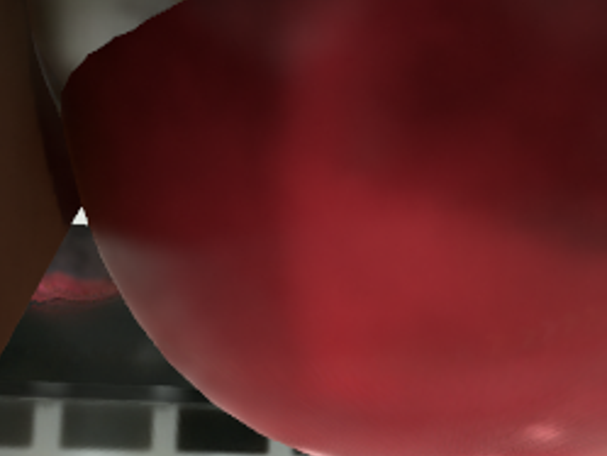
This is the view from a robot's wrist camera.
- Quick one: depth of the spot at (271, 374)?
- 8.2 cm.
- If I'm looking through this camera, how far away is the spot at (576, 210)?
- 7.2 cm.
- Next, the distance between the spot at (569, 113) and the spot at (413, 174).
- 0.8 cm.
